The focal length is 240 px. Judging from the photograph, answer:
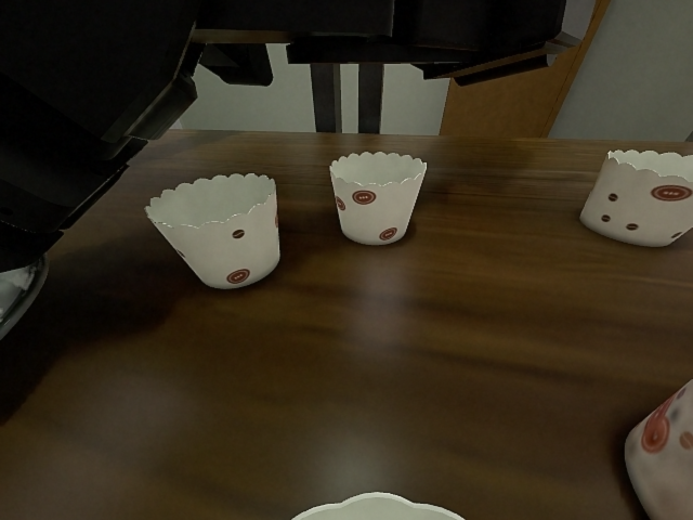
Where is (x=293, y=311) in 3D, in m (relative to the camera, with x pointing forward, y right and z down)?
(0.117, -0.026, 0.026)

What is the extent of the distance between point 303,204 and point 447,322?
0.506 feet

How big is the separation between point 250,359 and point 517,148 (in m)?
0.420

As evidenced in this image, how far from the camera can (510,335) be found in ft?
0.341

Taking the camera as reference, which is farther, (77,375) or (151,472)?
(77,375)

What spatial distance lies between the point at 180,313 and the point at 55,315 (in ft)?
0.206

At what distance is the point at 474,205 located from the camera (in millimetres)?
202

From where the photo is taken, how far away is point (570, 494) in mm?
65

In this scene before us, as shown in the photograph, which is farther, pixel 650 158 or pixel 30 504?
pixel 650 158

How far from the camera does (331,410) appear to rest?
0.271ft

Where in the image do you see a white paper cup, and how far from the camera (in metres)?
[654, 187], 0.133 metres

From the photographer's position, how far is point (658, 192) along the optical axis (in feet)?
0.437

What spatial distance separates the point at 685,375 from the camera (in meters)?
0.089

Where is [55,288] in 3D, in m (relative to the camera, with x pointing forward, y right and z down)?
(0.133, -0.164, 0.016)

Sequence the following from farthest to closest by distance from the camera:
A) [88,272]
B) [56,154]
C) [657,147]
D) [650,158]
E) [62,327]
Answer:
[657,147] > [650,158] > [88,272] > [62,327] > [56,154]

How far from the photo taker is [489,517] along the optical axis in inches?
2.44

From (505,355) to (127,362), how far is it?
0.156m

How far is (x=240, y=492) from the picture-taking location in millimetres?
67
